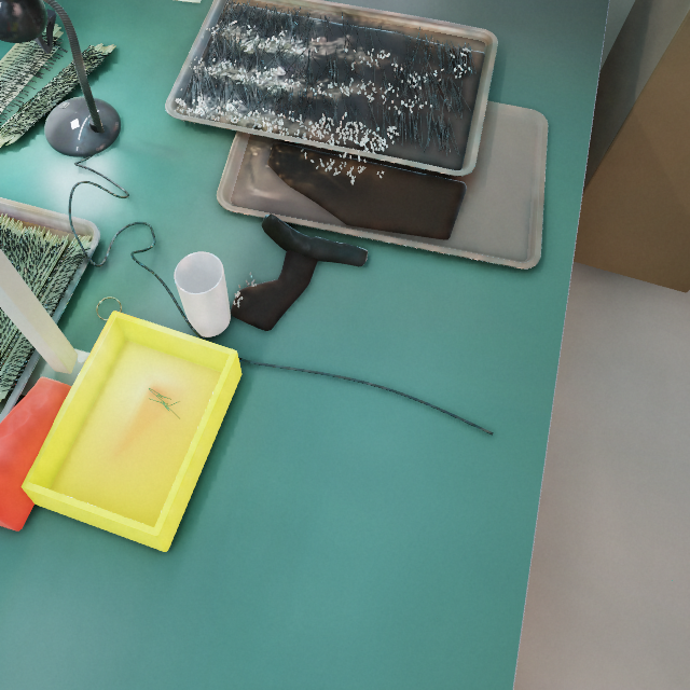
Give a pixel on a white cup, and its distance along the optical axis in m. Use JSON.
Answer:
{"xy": [208, 275], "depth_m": 1.102}

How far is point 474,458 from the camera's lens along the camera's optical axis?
3.559ft

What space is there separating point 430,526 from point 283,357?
0.356 m

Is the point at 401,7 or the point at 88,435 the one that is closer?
the point at 88,435

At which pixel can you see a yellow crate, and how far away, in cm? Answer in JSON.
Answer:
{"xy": [161, 444], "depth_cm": 106.6}

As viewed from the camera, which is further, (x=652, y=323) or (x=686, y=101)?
(x=652, y=323)

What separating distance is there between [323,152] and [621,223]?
101.6cm

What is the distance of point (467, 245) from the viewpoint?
125.3cm

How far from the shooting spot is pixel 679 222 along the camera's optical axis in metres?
1.862

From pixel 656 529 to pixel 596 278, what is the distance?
75.2cm

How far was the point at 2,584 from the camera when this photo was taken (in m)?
0.972

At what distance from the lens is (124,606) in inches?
38.11

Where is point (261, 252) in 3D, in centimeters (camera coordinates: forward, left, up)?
(122.8, 14.7, 16.3)

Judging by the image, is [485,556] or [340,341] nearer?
[485,556]

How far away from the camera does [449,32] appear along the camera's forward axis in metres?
1.463

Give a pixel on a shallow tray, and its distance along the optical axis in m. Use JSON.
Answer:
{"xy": [372, 21], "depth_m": 1.475}

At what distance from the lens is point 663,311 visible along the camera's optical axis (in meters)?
2.080

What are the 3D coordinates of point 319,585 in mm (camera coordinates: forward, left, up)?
(993, 36, -344)

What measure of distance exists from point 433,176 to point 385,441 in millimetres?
518

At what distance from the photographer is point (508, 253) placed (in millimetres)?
1249

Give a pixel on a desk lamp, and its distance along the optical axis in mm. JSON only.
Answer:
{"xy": [93, 118], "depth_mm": 1260}
